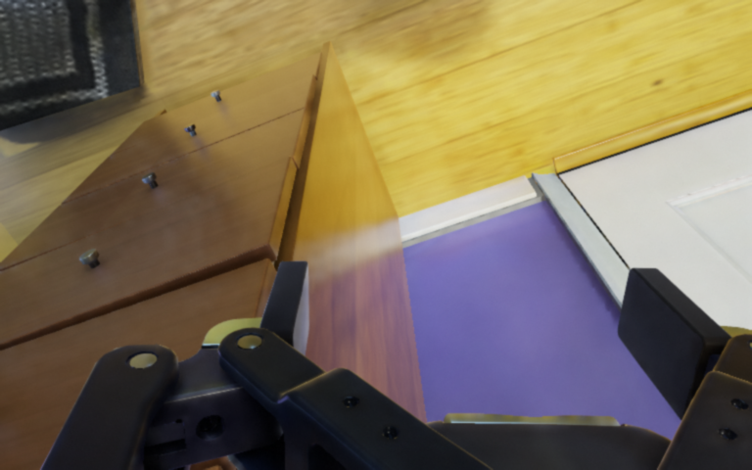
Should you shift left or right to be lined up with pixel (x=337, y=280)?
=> Looks like left.
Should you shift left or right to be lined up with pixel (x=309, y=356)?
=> Looks like left.
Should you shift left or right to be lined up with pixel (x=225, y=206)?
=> Looks like left.
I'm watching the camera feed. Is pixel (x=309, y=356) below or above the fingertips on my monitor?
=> Pixel (x=309, y=356) appears below the fingertips in the photo.
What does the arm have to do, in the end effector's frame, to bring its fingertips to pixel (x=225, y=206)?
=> Go 0.148 meters left, 0.096 meters down and 0.334 meters forward.
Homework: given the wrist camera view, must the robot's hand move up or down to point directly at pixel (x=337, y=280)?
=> Down, as the camera sees it.
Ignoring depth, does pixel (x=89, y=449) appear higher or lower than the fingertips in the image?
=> In the image, pixel (x=89, y=449) appears lower than the fingertips.
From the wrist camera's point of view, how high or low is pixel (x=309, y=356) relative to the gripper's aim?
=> You need 0.152 meters down.
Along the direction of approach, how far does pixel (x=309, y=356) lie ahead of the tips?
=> Approx. 0.187 meters.
